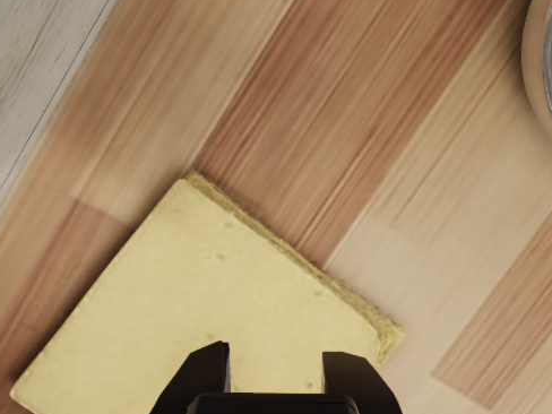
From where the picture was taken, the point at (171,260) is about 24.0 cm away.
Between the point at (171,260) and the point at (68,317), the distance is 4.4 cm.
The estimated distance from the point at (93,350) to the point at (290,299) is 7.5 cm.
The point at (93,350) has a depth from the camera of 24.7 cm.
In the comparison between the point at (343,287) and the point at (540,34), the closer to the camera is the point at (540,34).
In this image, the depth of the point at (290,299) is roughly 24.6 cm.
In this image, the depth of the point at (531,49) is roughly 22.0 cm.
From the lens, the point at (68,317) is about 24.4 cm away.
